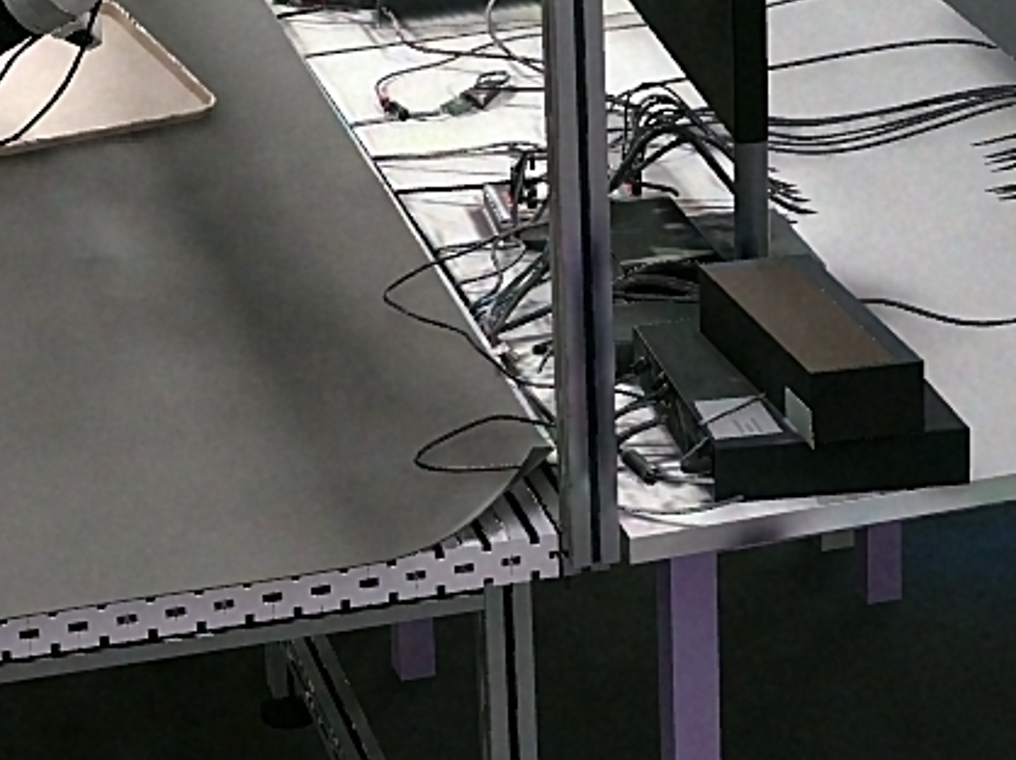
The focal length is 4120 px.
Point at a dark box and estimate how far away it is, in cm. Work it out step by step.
Pixel: (856, 355)
Opposite edges: (765, 392), (860, 302)
Apparent size = sqrt((860 - 765)^2 + (392 - 302)^2) = 131 px
Real size ≈ 11.4 cm
Distance = focal length * real size / apparent size = 4120 * 11.4 / 131 = 358.5 cm
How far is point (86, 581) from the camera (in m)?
3.31
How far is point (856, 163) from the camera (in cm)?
406.4
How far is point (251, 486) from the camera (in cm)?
344.7
